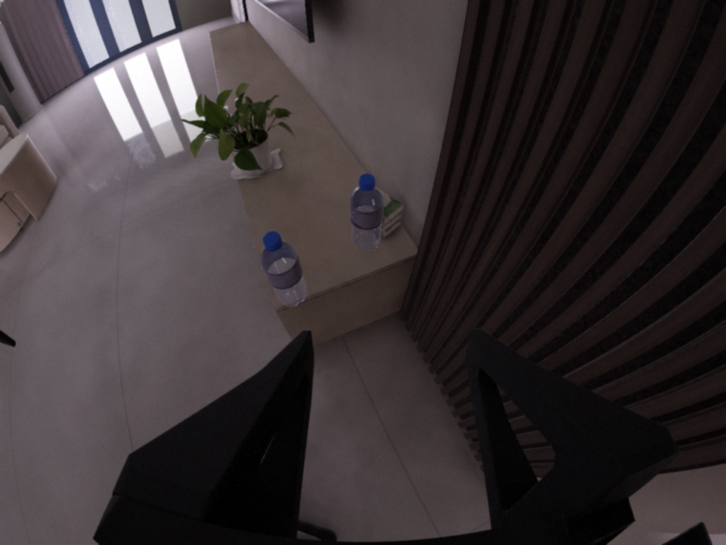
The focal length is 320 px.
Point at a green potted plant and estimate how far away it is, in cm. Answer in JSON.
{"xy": [253, 144], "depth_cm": 81.9}
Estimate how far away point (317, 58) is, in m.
0.853
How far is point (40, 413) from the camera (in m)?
0.692
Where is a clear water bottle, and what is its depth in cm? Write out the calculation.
Location: (372, 211)
Opposite edges: (350, 218), (382, 218)
Size in the image = 382 - 350 = 32 px
Actual size ≈ 6.4 cm
Distance from the camera = focal length × actual size / size in the image = 320 × 6.4 / 32 = 64.0 cm
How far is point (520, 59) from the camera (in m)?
0.244
